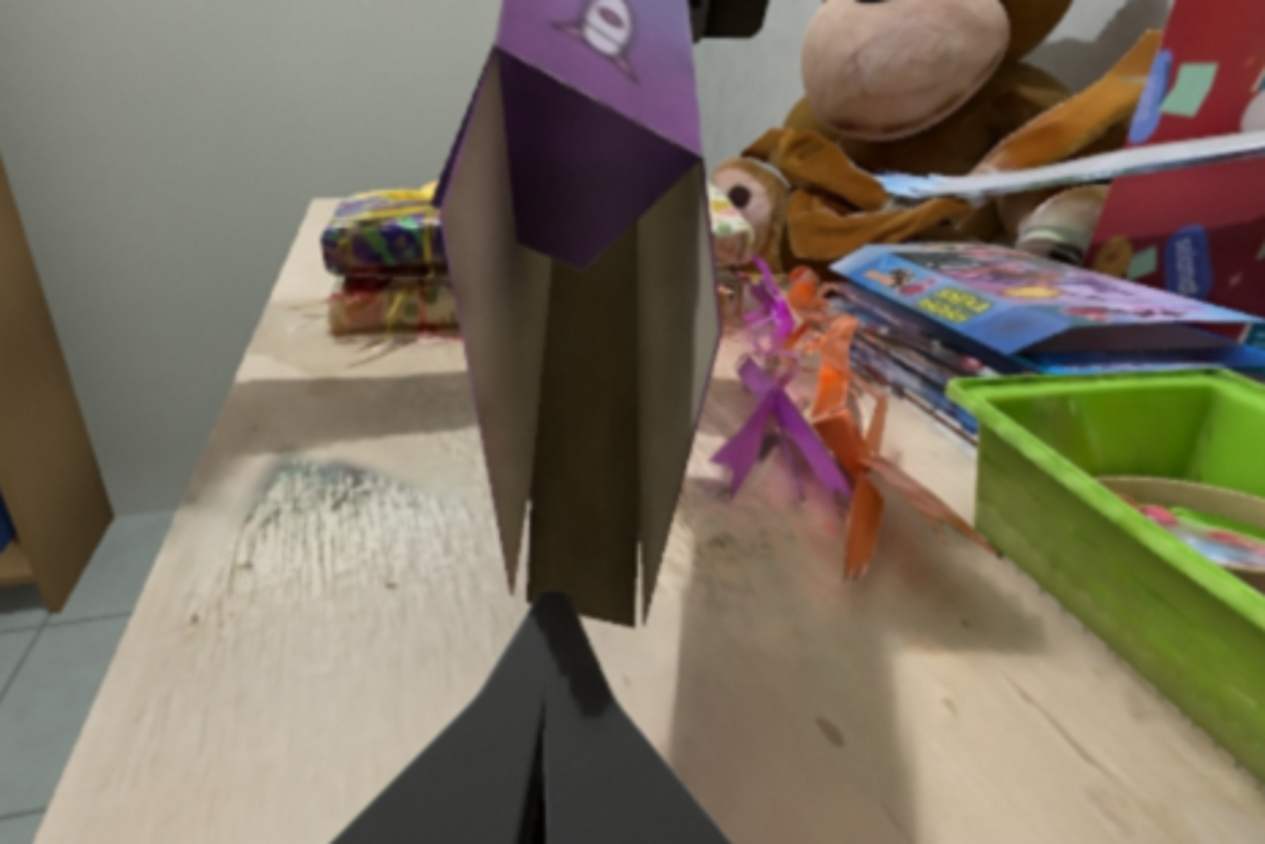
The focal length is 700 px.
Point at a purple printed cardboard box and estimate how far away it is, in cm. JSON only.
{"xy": [606, 77], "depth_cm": 9.1}
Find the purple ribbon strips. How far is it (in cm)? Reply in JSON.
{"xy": [758, 384], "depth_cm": 41.2}
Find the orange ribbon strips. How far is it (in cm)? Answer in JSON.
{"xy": [853, 454], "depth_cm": 35.2}
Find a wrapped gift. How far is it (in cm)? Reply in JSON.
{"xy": [362, 297], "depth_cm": 49.8}
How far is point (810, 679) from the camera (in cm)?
23.9
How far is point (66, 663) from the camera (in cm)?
124.2
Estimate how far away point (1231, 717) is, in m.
0.21
